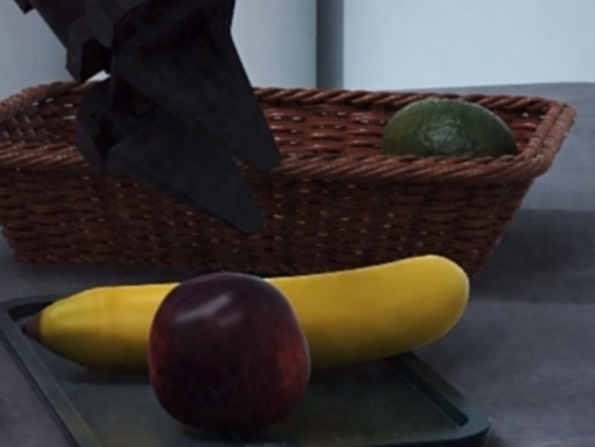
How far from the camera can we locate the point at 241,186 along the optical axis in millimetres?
1312

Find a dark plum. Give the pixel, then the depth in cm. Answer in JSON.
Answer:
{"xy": [257, 373], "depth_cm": 115.3}

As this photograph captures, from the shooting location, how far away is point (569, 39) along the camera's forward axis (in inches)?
86.54

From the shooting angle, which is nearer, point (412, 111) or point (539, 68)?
point (412, 111)

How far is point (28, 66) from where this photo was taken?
105.03 inches

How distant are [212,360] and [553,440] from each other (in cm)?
14.7

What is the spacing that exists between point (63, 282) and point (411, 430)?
31.7 cm

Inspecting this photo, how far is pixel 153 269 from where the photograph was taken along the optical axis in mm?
1483

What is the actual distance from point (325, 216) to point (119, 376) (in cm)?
20.5

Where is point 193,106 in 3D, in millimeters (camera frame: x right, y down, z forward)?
(-43, -48, 1226)

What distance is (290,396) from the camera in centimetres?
116.7

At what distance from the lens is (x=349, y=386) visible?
124.9cm

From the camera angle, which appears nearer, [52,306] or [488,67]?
[52,306]

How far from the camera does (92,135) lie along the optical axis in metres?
1.331

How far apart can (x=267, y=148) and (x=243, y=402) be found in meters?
0.127

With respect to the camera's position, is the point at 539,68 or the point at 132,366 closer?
the point at 132,366

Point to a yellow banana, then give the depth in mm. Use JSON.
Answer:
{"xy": [337, 333], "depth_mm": 1248}

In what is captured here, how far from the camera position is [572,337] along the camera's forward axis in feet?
4.445

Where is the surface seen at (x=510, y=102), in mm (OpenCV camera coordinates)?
(113, -64, 1581)
